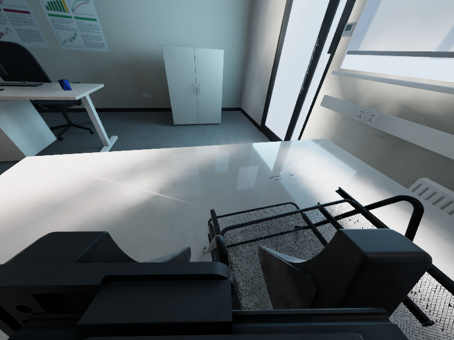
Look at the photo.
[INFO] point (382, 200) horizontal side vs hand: right
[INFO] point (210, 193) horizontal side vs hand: left
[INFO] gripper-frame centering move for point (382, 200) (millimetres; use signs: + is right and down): 266, 18
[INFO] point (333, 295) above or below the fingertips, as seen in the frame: below
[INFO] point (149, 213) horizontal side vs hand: left
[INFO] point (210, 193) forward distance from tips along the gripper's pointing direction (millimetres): 391
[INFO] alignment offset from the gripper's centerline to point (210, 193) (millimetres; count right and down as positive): -55, 180
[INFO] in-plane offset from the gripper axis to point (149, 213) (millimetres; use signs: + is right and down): -245, 193
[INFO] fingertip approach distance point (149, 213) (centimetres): 29.4
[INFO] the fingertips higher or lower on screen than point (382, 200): lower
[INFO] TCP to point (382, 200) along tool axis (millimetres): 104
